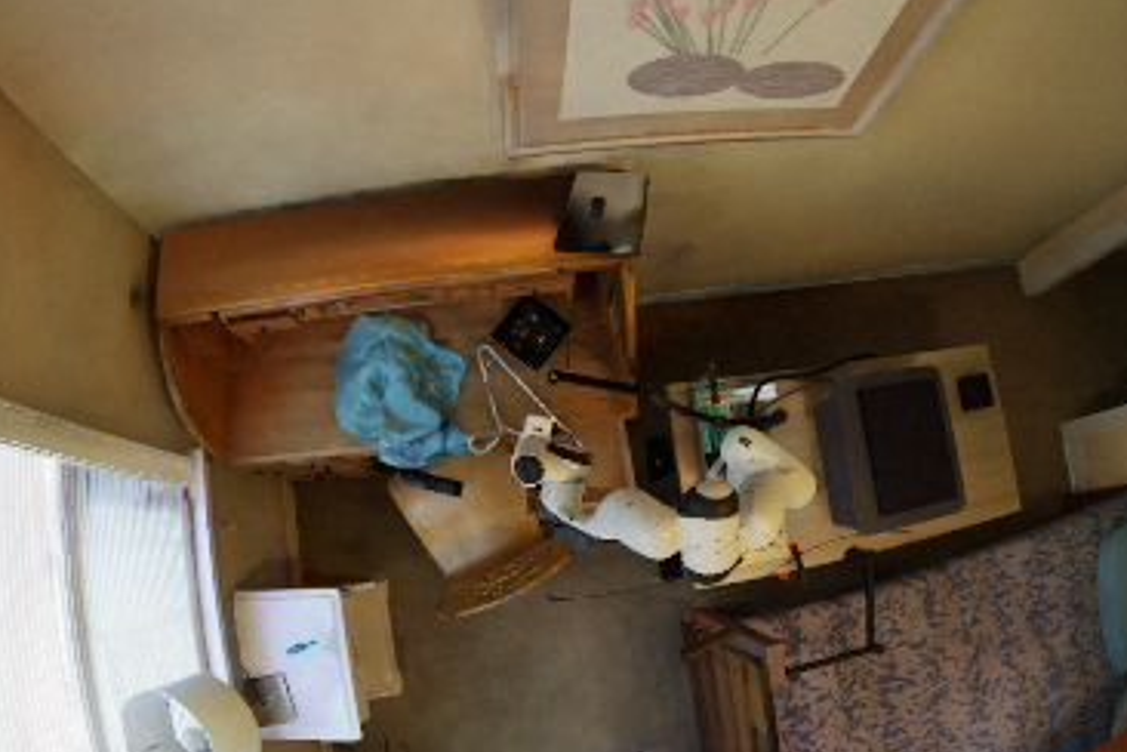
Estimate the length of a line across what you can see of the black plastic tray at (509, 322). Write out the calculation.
Physical size ≈ 17.1 cm
Edges: (508, 312), (554, 349)
Apparent size = √((554 − 508)² + (349 − 312)²) = 59 px
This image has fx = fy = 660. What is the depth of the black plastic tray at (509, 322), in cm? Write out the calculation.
Depth = focal length × physical size ÷ apparent size = 660 × 17.1 ÷ 59 = 191.3 cm
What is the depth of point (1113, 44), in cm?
130.7
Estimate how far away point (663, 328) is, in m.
2.81
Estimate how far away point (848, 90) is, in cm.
143.5
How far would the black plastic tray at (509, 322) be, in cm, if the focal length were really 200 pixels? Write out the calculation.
Depth = focal length × physical size ÷ apparent size = 200 × 17.1 ÷ 59 = 58.0 cm
